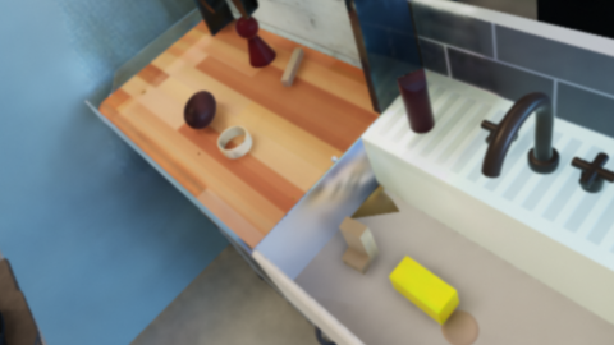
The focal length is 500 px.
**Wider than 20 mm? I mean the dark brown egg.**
Yes

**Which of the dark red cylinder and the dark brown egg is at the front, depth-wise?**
Should be the dark red cylinder.

